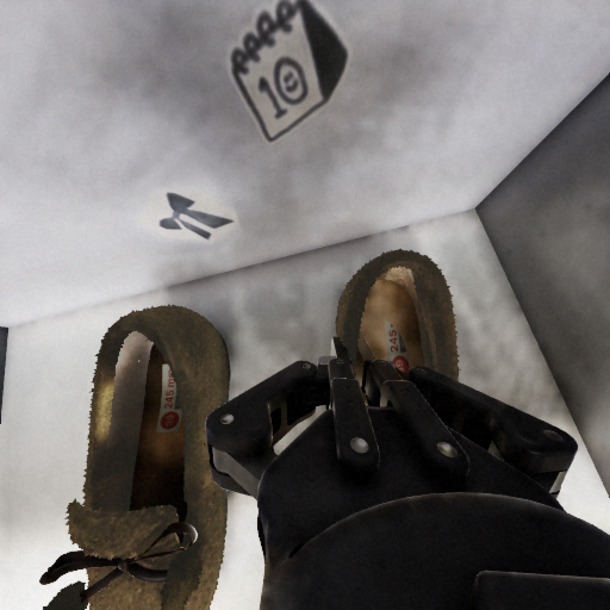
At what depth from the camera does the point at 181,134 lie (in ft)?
0.345

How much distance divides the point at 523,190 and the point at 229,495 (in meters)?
0.353

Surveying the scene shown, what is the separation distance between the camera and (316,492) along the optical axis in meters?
0.061

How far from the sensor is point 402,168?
15.9 centimetres

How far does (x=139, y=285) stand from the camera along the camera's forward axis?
23.5cm

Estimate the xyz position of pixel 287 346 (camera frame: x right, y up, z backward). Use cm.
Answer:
(-1.7, -4.0, -22.5)

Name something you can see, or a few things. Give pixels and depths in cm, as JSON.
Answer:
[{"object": "brown fuzzy shoe", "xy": [167, 371], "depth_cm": 19.4}]

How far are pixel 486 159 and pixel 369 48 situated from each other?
0.437ft

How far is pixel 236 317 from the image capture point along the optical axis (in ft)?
0.775

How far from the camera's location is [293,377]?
110 mm

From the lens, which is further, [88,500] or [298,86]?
[88,500]

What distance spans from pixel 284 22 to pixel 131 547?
24.6 cm

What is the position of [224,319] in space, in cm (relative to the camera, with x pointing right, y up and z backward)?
(-8.3, -1.5, -23.7)

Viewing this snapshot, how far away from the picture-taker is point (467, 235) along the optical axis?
23.2 cm

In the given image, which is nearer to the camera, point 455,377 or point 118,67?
point 118,67

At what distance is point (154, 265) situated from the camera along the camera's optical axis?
0.204 m

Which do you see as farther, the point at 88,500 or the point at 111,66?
the point at 88,500

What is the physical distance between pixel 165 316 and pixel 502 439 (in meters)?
0.189
